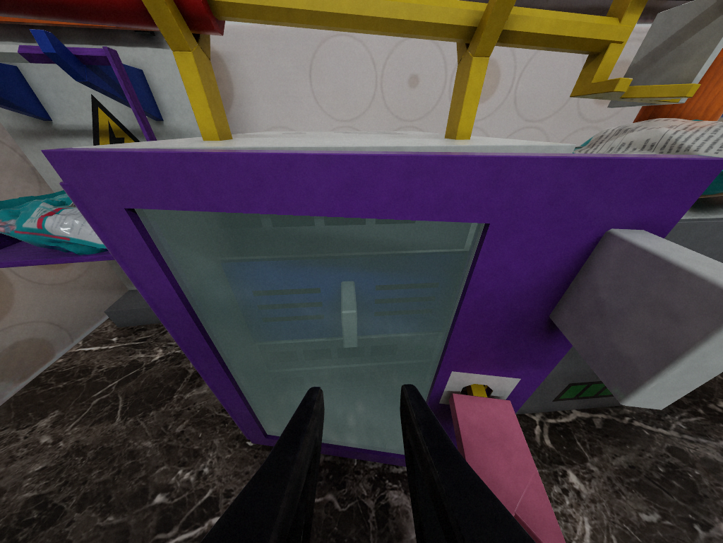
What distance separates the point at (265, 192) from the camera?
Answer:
approx. 68 millimetres
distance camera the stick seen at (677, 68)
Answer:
approx. 119 millimetres
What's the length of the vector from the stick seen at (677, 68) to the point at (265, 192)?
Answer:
approx. 227 millimetres
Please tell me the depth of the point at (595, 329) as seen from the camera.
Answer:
approx. 64 millimetres
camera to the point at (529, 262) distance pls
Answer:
approx. 70 millimetres
